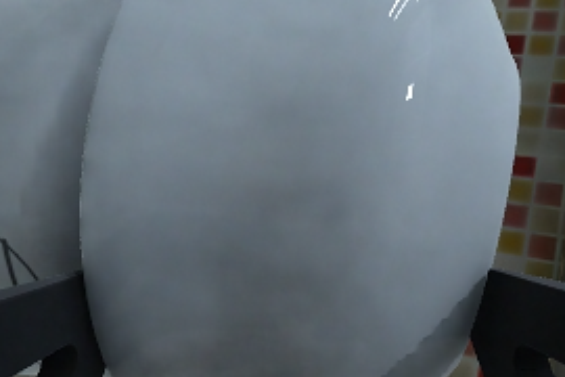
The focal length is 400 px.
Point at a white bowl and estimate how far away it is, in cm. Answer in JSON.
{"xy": [275, 139], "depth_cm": 5.5}
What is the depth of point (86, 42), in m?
0.077
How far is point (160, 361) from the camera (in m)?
0.068
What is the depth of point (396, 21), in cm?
5.5
